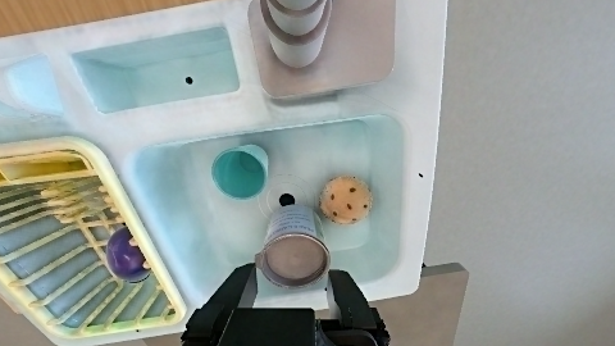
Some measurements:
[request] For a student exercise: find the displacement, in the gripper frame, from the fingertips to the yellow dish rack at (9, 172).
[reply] left 19.2 cm / up 7.3 cm / forward 1.5 cm
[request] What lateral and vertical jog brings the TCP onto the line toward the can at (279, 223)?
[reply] left 1.5 cm / up 1.6 cm
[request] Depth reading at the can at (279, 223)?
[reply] 19.0 cm
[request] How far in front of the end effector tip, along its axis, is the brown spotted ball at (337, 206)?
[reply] 6.6 cm
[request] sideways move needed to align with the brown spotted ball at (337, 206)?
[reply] right 4.1 cm
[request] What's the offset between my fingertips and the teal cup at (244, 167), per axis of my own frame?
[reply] left 5.4 cm / up 6.6 cm / forward 8.5 cm
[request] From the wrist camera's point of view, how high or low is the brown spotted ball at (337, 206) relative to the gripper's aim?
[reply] up 3.0 cm
